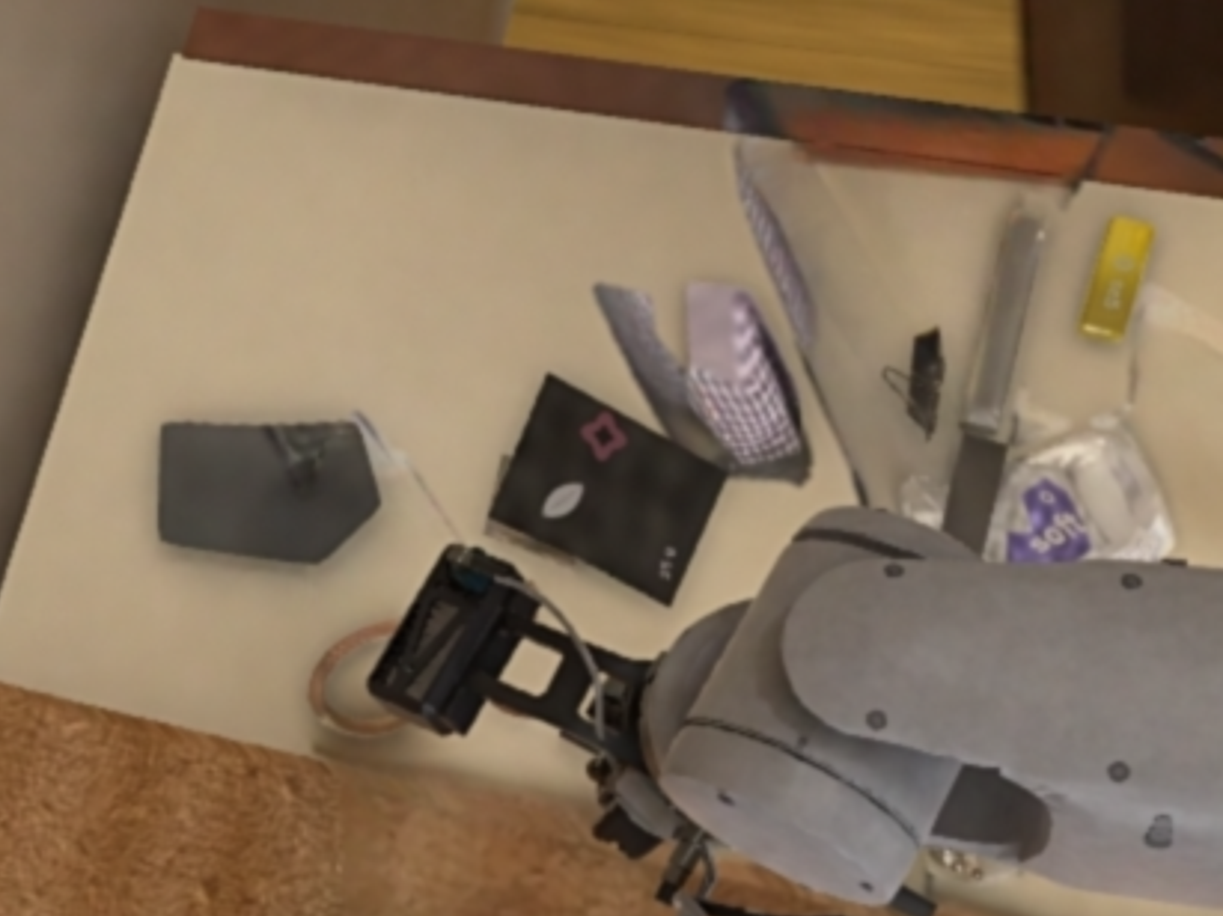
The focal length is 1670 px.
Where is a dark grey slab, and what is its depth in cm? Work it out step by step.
Pixel: (236, 474)
Edge pixels: (157, 492), (377, 492)
Span in the image = 377 - 157 = 220 px
True span: about 10.8 cm
Distance from the camera = focal length * true span / span in the image = 1670 * 10.8 / 220 = 82.0 cm
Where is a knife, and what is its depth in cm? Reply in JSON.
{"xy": [977, 474], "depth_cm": 76.1}
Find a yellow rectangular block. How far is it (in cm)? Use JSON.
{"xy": [1117, 289], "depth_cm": 77.8}
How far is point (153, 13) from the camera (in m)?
0.946
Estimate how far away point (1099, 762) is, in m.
0.426
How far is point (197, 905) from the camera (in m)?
0.745
